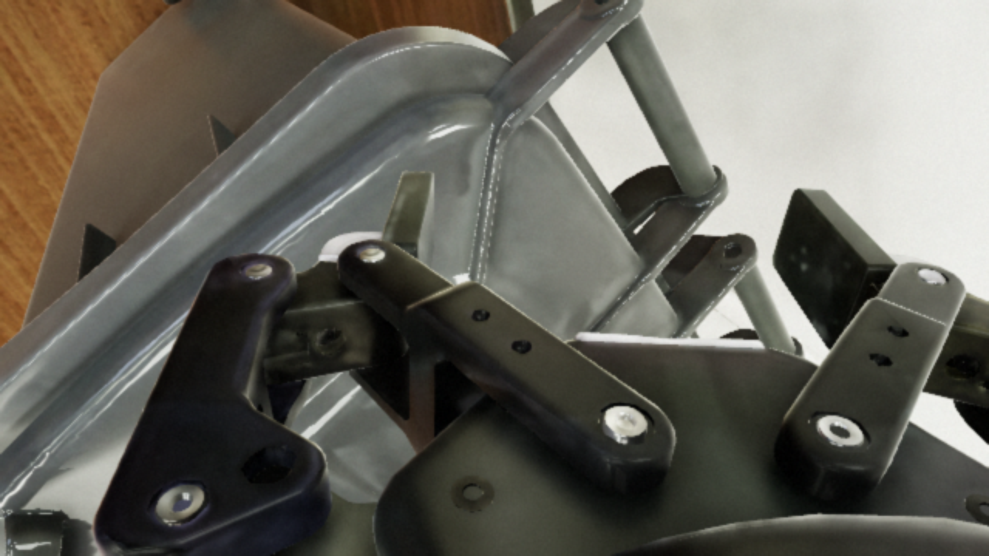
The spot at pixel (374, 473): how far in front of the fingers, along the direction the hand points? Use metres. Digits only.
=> 0.096
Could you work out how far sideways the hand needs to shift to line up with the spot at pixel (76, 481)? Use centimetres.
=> left 23.2
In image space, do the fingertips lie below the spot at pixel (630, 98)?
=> yes
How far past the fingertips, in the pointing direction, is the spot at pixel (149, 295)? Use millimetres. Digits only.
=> 110
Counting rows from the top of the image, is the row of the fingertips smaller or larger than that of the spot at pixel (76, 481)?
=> smaller
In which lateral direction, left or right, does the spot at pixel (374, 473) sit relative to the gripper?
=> left
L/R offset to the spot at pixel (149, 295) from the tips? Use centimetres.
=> left 19.9
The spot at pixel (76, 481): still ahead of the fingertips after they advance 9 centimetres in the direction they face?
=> no
